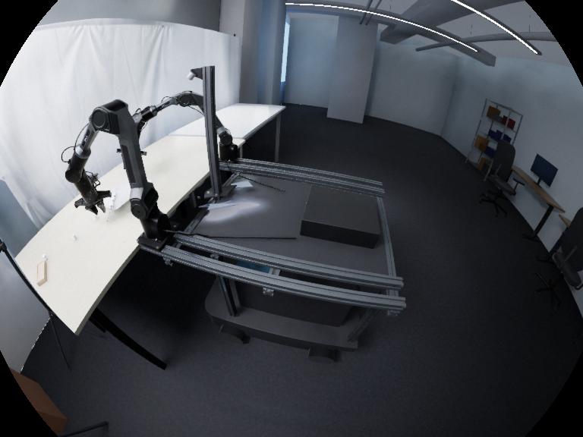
Determine the additional camera distance of the point at (82, 343) over the point at (246, 259). -> 0.169 meters
Determine the additional camera distance of the point at (185, 215) over the point at (91, 275). -> 1.372 meters
Determine the additional camera distance of the point at (275, 111) over the point at (156, 223). -> 1.589 meters
Depth to the point at (288, 225), please. -> 0.774 meters
Please determine how far apart the point at (275, 111) and the point at (91, 275) are. -> 2.187 meters
The point at (185, 215) to the point at (156, 223), how far? -> 1.399 meters
